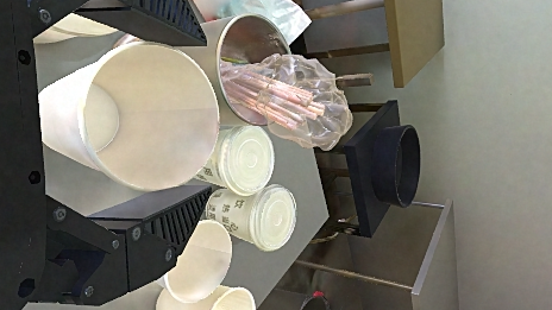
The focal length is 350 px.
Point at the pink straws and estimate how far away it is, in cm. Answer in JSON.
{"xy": [312, 107], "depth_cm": 27.3}
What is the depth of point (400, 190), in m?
1.638
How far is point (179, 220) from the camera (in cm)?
16.3
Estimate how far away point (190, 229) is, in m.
0.173
